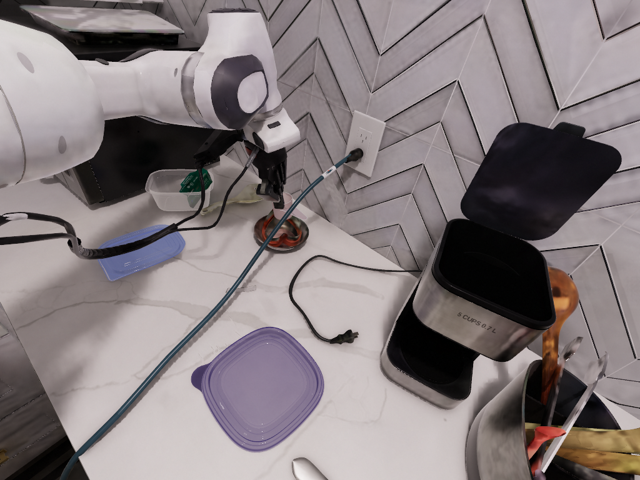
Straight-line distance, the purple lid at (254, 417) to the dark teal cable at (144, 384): 6.5 in.
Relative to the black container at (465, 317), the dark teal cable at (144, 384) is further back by 2.5 in.
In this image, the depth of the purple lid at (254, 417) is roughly 17.5 in.
